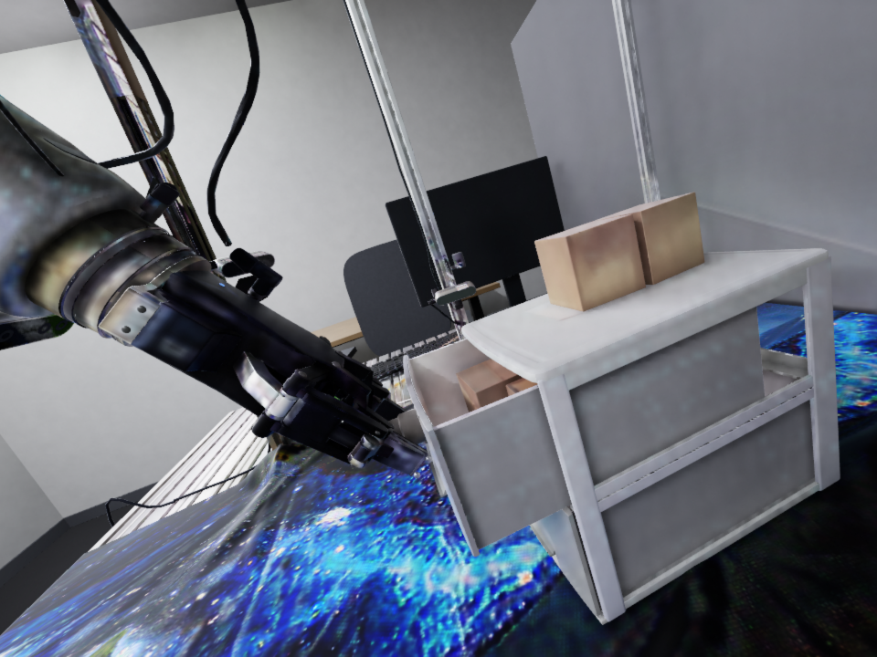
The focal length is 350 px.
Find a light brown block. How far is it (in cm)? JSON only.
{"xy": [591, 275], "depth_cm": 26.9}
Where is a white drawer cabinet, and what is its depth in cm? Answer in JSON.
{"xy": [643, 441], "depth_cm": 23.4}
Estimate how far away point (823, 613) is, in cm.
21.6
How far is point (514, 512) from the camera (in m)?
0.219
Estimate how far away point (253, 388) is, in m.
0.199
